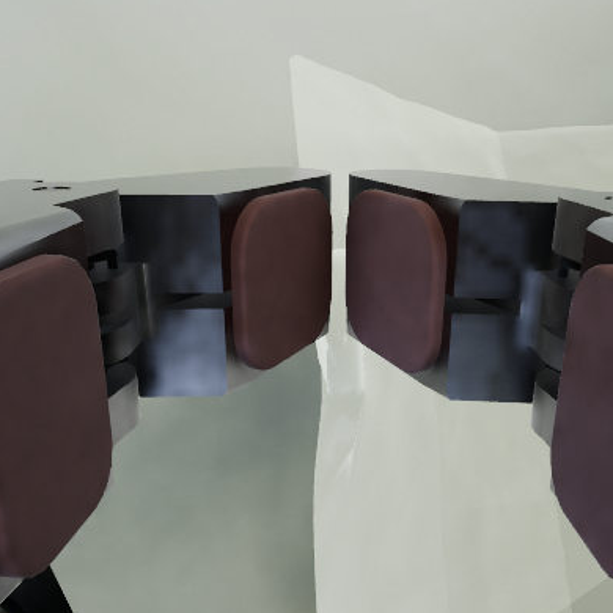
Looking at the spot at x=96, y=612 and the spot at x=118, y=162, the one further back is the spot at x=118, y=162.
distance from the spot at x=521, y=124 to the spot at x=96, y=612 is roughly 20.0 centimetres
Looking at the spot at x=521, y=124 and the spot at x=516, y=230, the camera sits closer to the spot at x=516, y=230.
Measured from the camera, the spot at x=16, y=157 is 22.8 centimetres away.
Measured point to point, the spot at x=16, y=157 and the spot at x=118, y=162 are 3.4 centimetres apart.
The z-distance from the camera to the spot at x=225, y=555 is 18.5 centimetres.
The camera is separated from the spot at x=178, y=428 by 19.7 centimetres.
